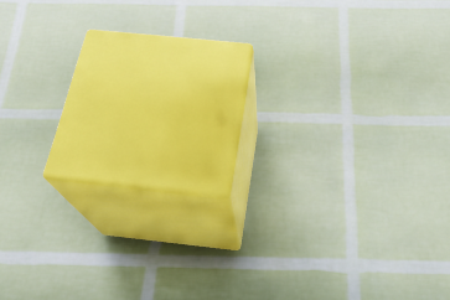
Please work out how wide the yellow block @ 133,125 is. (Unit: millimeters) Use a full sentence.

The width of the yellow block @ 133,125 is 42 millimetres.

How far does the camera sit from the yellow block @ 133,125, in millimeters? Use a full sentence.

From the lens, the yellow block @ 133,125 is about 91 millimetres away.

